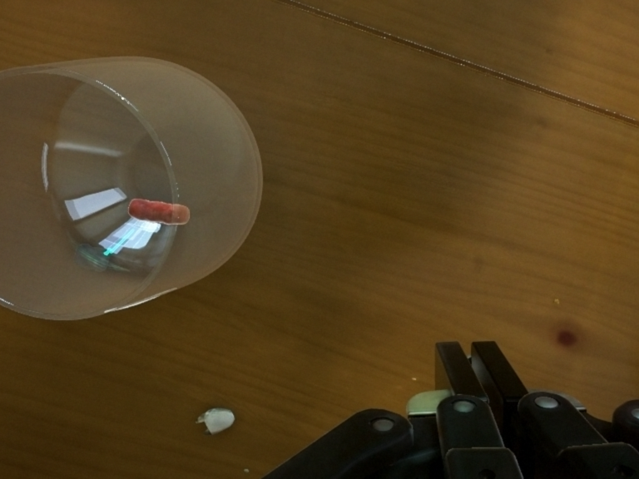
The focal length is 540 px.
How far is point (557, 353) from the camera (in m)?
0.272
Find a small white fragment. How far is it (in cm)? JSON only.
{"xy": [213, 417], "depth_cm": 27.3}
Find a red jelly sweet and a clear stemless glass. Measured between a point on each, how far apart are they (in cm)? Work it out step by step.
Red jelly sweet: at (148, 207), depth ≈ 23.7 cm
Clear stemless glass: at (41, 177), depth ≈ 21.8 cm
Gap in the image plane ≈ 3.7 cm
Depth gap = 23.7 − 21.8 = 1.9 cm
Straight-line distance = √(gap in the image plane² + depth gap²) = √(3.7² + 1.9²) = 4.2 cm
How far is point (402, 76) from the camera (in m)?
0.246
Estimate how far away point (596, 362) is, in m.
0.273
